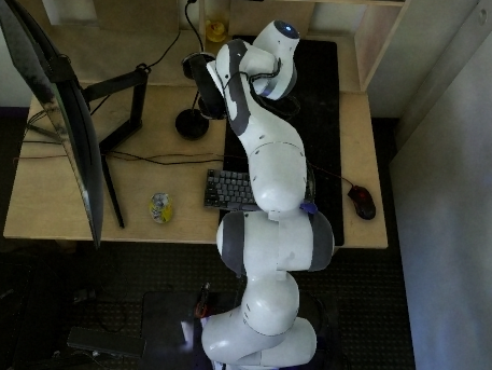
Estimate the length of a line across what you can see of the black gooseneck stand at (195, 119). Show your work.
Real span ≈ 11.2 cm
Opposite edges: (184, 110), (208, 129)
Apparent span = √((208 − 184)² + (129 − 110)²) = 31 px
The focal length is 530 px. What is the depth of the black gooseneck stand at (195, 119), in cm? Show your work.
Distance from the camera = focal length × real span ÷ apparent span = 530 × 11.2 ÷ 31 = 191.5 cm
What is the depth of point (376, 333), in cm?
229.1
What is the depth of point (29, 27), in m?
1.382
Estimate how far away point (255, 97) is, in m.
1.123
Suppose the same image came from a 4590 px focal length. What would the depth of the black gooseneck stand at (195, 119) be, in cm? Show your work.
Distance from the camera = focal length × real span ÷ apparent span = 4590 × 11.2 ÷ 31 = 1658.3 cm
